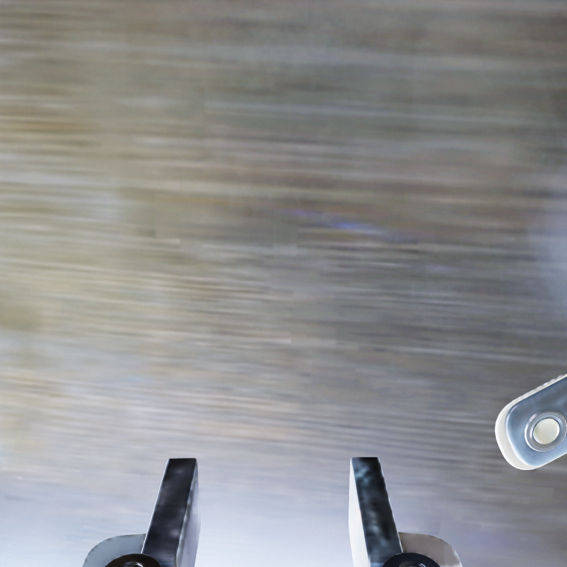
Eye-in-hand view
Q: Seen from the camera, which is farther off, point column 66, row 209 or point column 476, row 2?
A: point column 66, row 209
Q: What is the distance between the camera and point column 135, row 414, in cm?
A: 26.4
Q: Estimate how far point column 476, row 2 lies from point column 135, row 414 in the physical scene. Give it in cm.
A: 20.4
Q: Can you tell how far point column 269, row 428 is from the camera, in cm?
A: 26.3
Q: Estimate the distance that separates point column 66, row 209 and point column 269, row 428. Give it in cm.
A: 12.1
Q: How far from the camera would you say point column 60, row 319 is, in cm?
A: 25.0
Q: What is the distance between the camera and point column 534, row 157, in cm?
A: 21.9
